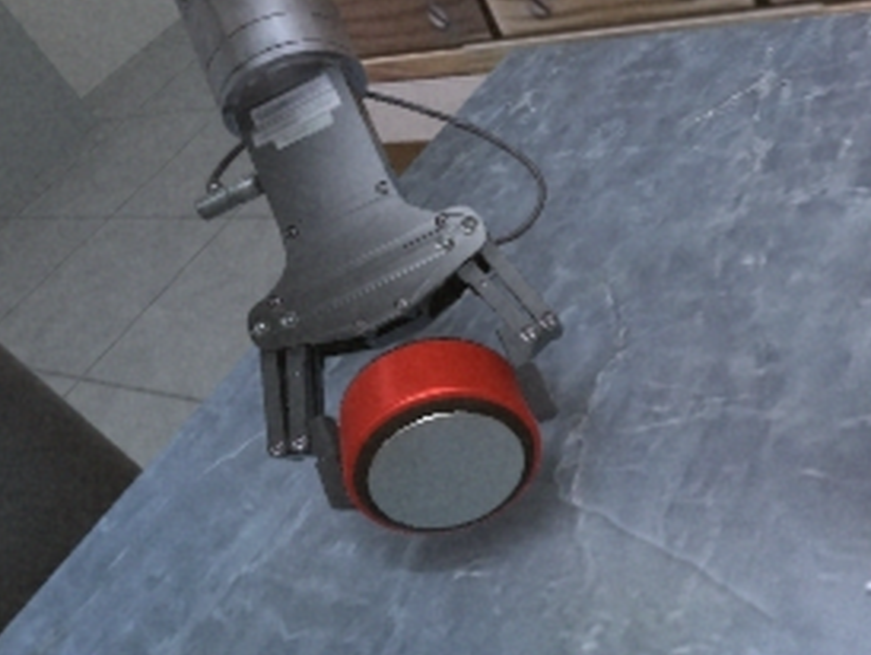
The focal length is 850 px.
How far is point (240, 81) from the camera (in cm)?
30.0
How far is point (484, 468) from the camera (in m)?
0.280
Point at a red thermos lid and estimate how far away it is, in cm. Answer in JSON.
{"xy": [440, 475], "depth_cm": 27.7}
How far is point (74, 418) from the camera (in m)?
0.484
